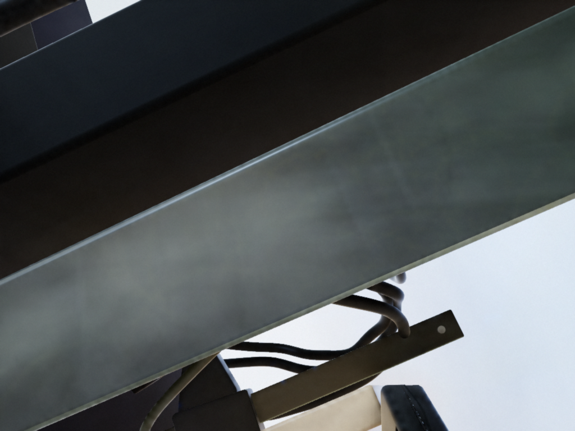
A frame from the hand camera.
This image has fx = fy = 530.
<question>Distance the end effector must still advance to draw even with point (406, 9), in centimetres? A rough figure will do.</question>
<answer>3 cm</answer>
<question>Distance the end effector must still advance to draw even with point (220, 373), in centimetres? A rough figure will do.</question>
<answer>14 cm</answer>
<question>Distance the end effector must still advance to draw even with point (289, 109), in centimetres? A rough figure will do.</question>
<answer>5 cm</answer>
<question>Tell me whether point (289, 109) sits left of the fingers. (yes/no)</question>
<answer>yes</answer>
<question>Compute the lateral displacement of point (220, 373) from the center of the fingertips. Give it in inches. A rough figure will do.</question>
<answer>3 in to the left</answer>
